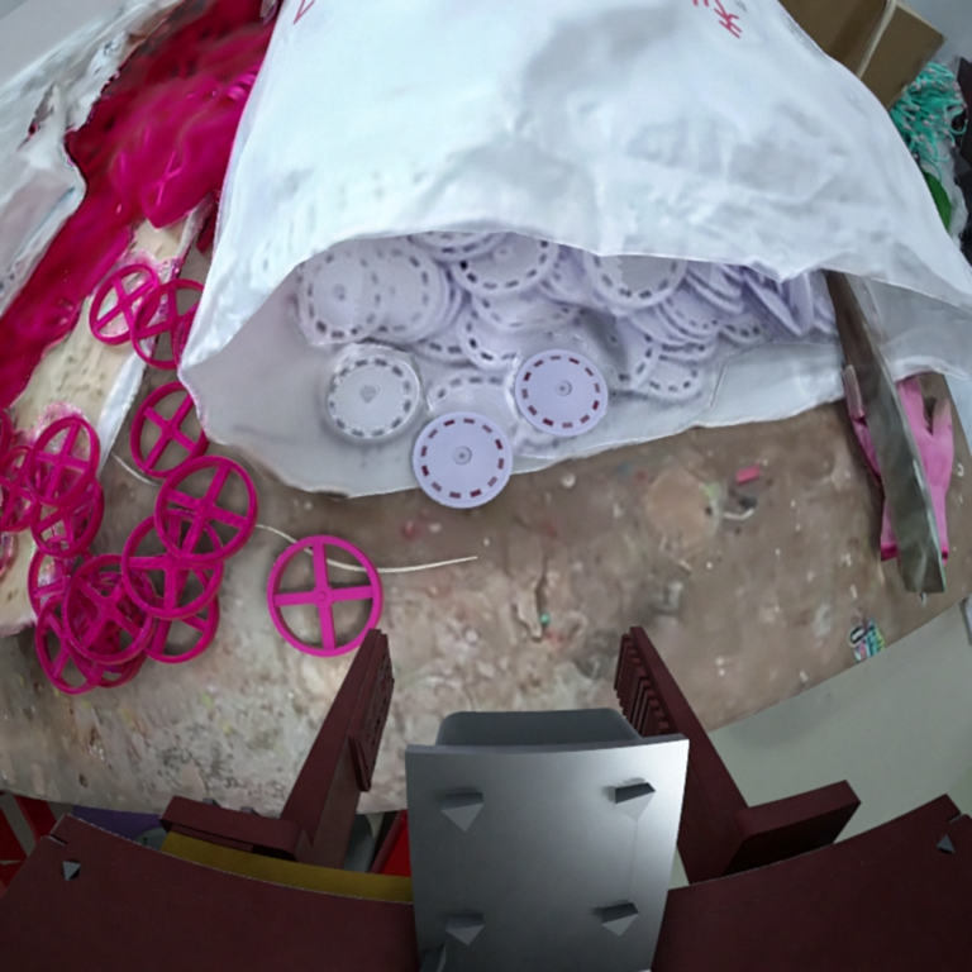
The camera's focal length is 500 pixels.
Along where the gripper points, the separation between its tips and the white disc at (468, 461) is 5.0 inches.
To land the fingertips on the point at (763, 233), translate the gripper 4.9 inches right, 5.9 inches up and 3.7 inches forward.
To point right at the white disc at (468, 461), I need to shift 0.6 inches left and 1.2 inches up.
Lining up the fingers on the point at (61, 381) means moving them 12.3 inches left and 3.5 inches up.
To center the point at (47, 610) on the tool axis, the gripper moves 11.1 inches left and 1.9 inches down.
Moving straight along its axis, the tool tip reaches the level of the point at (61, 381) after 6.0 inches.
